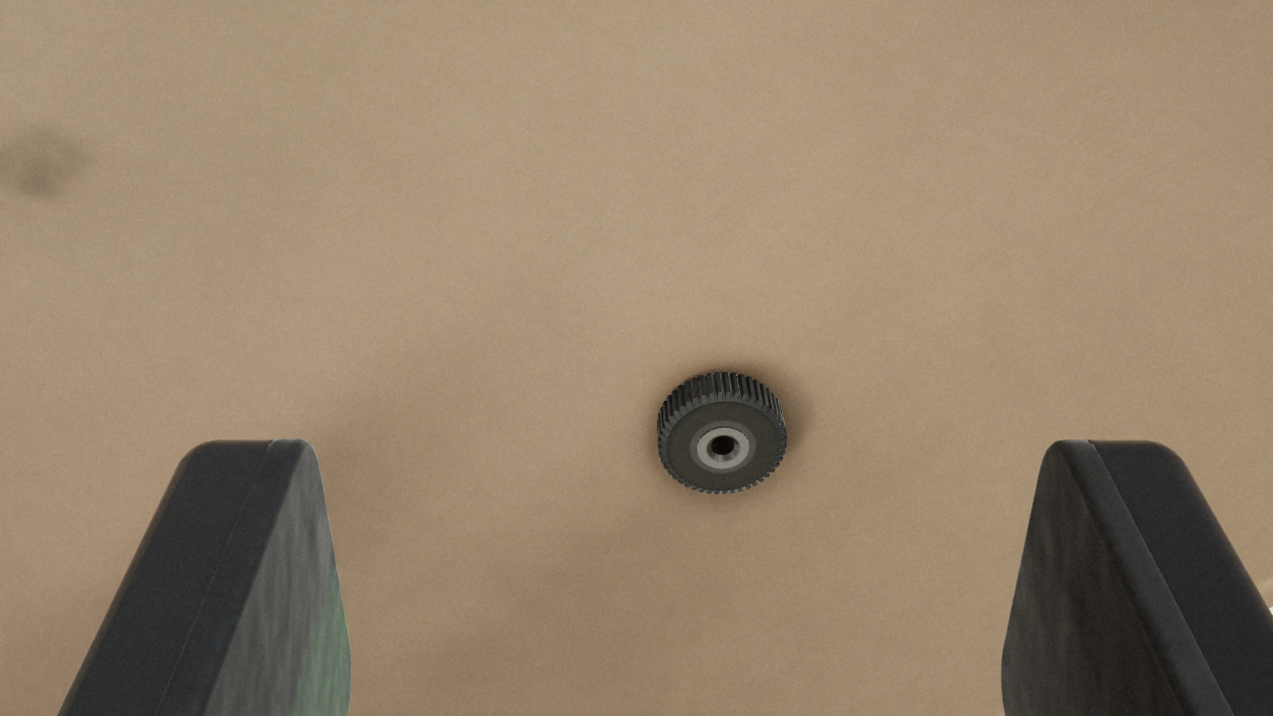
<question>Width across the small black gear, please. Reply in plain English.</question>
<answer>The breadth of the small black gear is about 2.0 centimeters.</answer>
